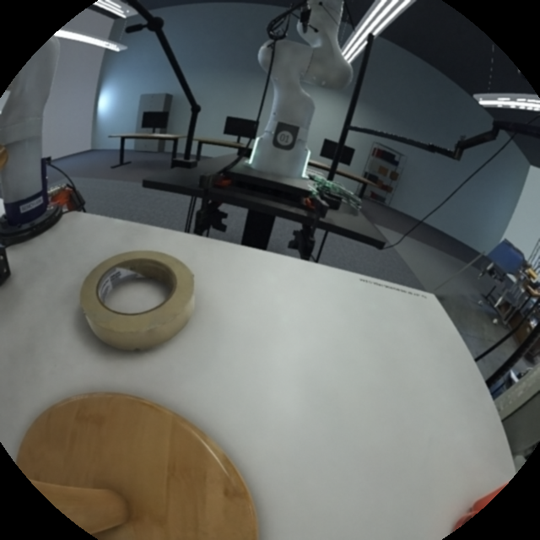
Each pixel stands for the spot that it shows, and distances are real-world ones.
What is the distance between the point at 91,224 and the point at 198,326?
282 millimetres

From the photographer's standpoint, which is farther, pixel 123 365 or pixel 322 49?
pixel 322 49

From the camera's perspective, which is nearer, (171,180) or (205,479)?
(205,479)

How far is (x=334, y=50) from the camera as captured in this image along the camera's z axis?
33.6 cm

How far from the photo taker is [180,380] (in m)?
0.144

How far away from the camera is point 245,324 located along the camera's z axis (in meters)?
0.208

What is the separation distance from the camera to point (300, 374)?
0.574ft

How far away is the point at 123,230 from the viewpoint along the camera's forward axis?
0.950ft

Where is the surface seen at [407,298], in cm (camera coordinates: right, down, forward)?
(23.3, 4.8, 32.2)

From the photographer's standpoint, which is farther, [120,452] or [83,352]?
[83,352]

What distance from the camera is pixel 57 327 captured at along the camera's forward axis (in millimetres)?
133

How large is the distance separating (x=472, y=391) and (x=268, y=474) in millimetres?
281

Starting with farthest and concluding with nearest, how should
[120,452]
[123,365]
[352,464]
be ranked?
[123,365] > [352,464] > [120,452]

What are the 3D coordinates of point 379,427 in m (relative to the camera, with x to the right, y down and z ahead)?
(0.093, 0.134, 0.138)

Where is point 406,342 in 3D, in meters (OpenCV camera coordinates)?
(0.174, 0.092, 0.234)

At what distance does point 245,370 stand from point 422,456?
7.24 inches

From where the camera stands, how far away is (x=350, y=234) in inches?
18.02

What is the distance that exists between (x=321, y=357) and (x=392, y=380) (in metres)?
0.084

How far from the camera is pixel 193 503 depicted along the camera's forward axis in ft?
0.216

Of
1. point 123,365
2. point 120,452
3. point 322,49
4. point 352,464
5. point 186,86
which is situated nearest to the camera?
point 120,452

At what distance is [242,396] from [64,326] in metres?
0.177

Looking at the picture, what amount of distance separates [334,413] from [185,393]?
118 millimetres

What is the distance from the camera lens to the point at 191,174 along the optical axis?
1.762 feet
